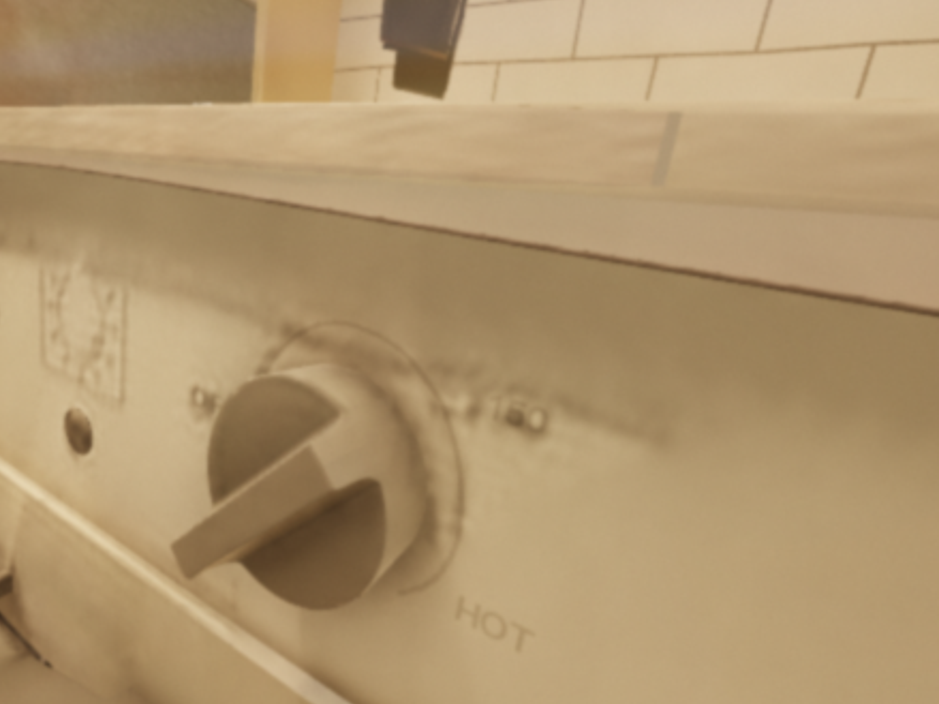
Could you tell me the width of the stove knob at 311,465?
4.0 cm

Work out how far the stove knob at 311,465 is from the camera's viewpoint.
5.9 cm

